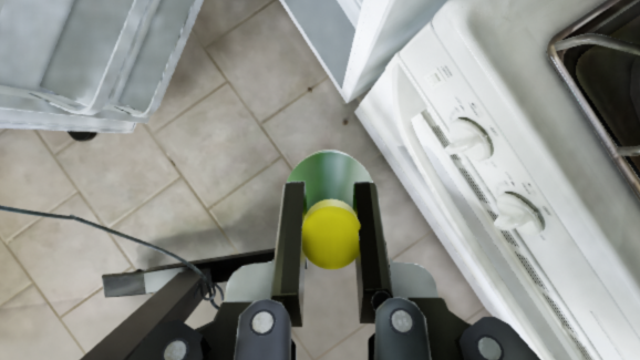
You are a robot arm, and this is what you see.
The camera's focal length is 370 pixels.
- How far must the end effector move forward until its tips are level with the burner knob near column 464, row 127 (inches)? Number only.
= 7.7
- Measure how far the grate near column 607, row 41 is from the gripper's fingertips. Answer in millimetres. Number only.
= 271
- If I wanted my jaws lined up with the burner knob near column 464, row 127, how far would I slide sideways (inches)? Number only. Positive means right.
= 5.3
